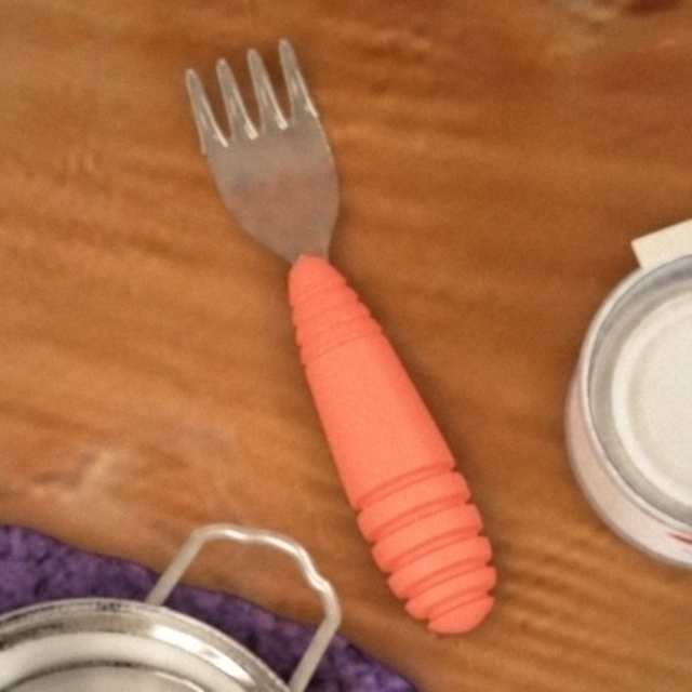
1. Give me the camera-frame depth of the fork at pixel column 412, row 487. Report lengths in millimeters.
530 mm
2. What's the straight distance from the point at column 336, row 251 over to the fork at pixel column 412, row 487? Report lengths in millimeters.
65 mm
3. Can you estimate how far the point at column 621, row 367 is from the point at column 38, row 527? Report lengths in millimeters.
131 mm
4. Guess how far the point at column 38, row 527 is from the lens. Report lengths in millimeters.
548 mm
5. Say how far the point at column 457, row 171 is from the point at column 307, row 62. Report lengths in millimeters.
44 mm
